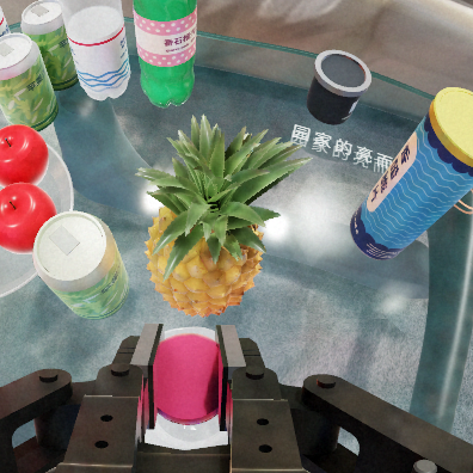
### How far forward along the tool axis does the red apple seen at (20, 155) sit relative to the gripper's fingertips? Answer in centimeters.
26.5 cm.

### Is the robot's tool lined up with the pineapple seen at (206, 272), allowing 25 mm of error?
yep

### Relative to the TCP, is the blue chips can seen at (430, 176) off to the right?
yep

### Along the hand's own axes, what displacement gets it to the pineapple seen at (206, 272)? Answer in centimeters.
It's 0.9 cm right, 1.1 cm down and 16.6 cm forward in the gripper's frame.

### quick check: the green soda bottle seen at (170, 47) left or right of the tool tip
Going by the photo, left.

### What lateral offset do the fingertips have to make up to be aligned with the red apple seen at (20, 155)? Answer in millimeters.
Estimate: 170 mm left.

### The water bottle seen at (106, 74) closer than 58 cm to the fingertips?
yep

